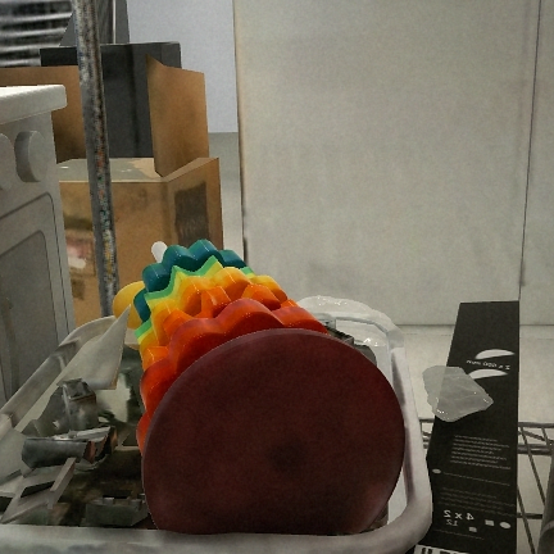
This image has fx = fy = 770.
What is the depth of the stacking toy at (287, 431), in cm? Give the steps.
Physical span ≈ 14.7 cm
Endpoints: (147, 430), (405, 433)
Span in the image = sqrt((405 - 147)^2 + (433 - 430)^2) = 258 px
Depth = focal length * physical span / span in the image = 770 * 14.7 / 258 = 43.9 cm
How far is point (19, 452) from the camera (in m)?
0.53
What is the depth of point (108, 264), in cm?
78.6
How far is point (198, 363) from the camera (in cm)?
41.0
